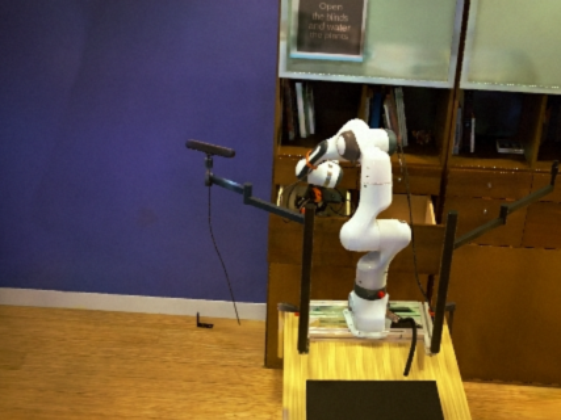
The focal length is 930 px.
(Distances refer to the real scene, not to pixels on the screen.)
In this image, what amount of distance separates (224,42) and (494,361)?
1901mm

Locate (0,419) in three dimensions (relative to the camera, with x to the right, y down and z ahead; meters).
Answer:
(-1.194, 0.894, 4.003)

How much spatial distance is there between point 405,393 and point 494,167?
4.240 feet

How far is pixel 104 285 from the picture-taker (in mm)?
4712

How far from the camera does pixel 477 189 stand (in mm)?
3894

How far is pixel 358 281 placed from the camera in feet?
11.033

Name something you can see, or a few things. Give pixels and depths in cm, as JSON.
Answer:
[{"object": "drawer", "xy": [507, 190], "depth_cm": 388.9}]

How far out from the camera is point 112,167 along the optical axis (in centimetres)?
441.2

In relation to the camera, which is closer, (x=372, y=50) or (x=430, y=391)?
(x=430, y=391)

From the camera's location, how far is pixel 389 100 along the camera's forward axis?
156.13 inches

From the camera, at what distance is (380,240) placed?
10.678 ft

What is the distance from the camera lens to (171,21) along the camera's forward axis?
160.44 inches

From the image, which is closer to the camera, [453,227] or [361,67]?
[453,227]

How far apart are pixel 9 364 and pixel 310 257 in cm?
194.9

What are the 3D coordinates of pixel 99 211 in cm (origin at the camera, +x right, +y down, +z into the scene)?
(-87.6, 1.0, 452.4)

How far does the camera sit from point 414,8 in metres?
3.578

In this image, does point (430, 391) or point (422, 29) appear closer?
point (430, 391)

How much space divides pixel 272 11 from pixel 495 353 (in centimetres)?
184.5
